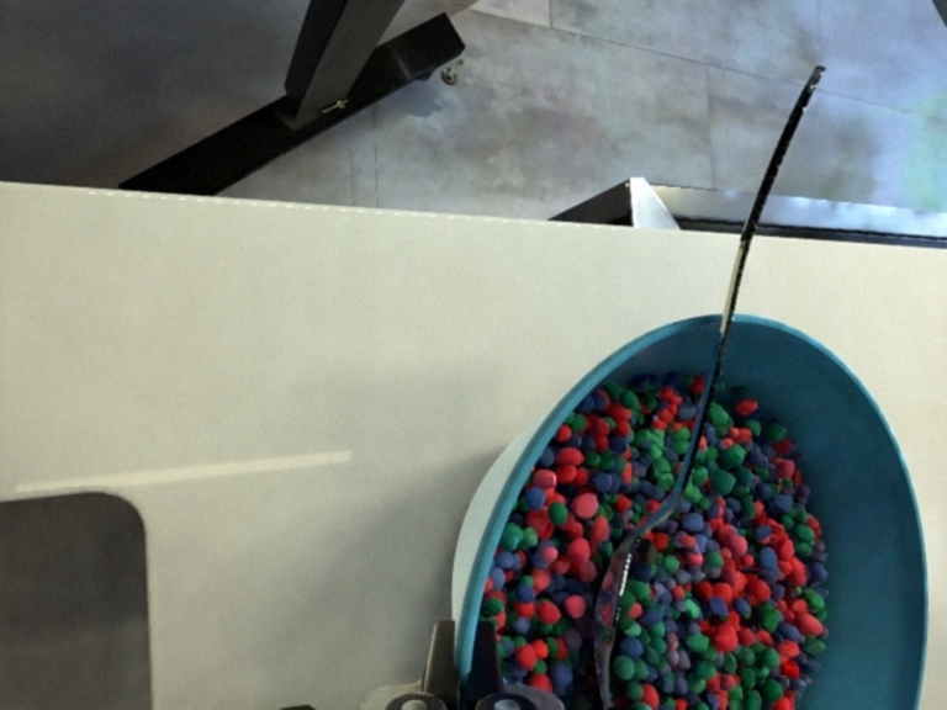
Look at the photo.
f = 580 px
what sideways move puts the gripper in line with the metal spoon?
right 4.3 centimetres
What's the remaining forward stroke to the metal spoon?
1.2 centimetres
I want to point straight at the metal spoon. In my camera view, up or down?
up
